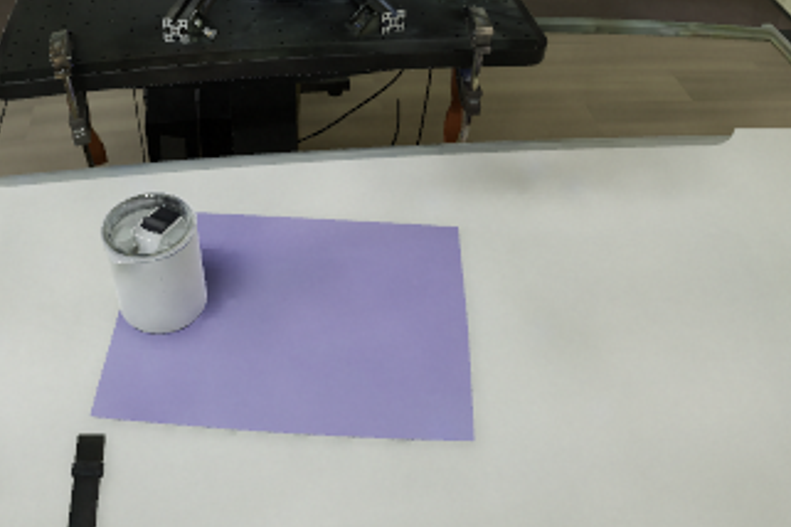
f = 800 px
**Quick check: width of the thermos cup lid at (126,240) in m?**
about 0.08 m

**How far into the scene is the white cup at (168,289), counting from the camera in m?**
about 0.68 m

